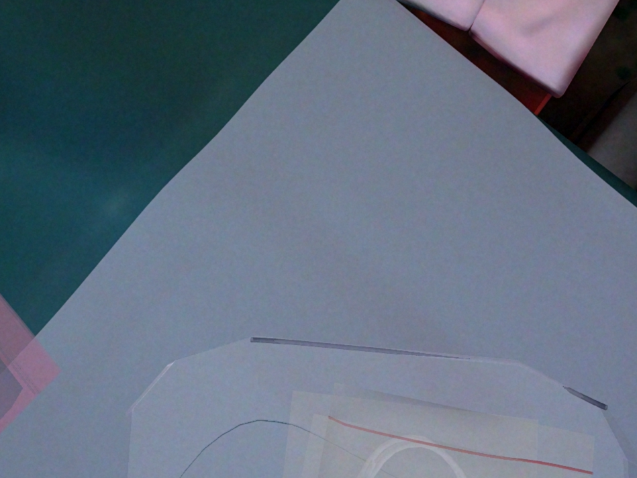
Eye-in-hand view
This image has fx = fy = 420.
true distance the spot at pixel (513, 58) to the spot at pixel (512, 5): 7.5 cm
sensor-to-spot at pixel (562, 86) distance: 52.8 cm
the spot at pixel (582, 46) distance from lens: 53.3 cm
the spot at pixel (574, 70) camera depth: 53.0 cm
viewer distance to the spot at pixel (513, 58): 53.5 cm
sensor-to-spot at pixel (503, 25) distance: 54.1 cm
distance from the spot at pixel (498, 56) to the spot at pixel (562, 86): 8.9 cm
